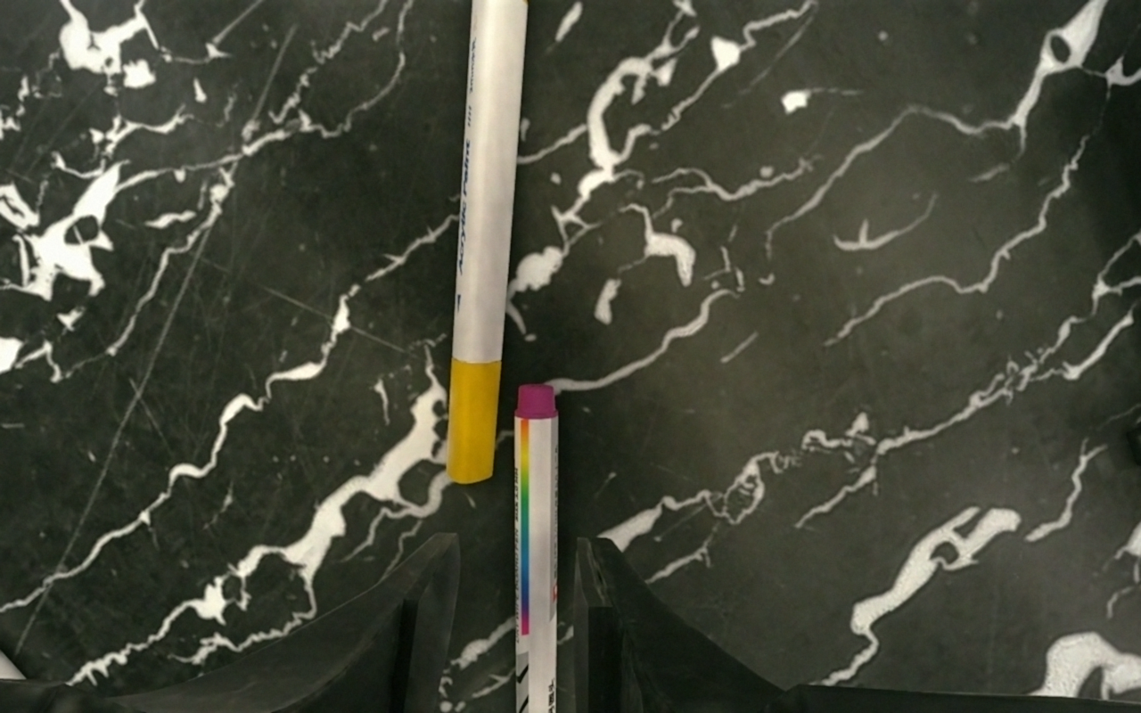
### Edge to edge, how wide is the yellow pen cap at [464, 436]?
Close to 1.2 cm.

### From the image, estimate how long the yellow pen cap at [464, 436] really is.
3.0 cm, roughly.

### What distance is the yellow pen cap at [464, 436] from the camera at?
That's 15.9 cm.

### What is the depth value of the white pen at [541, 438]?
Roughly 16.0 cm from the viewpoint.

